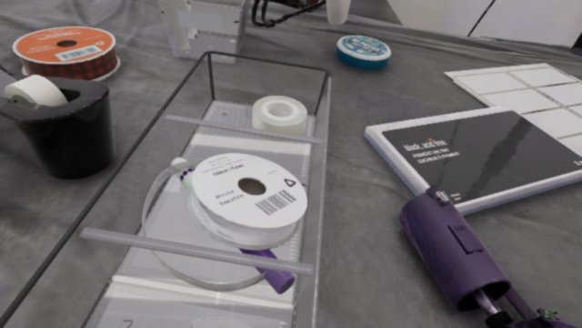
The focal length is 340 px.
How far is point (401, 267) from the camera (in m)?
0.240
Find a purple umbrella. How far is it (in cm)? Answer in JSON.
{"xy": [461, 248], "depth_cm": 20.9}
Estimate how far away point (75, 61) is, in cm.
35.1
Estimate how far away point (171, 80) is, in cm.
39.6
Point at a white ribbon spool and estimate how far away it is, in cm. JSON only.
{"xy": [250, 199], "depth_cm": 22.4}
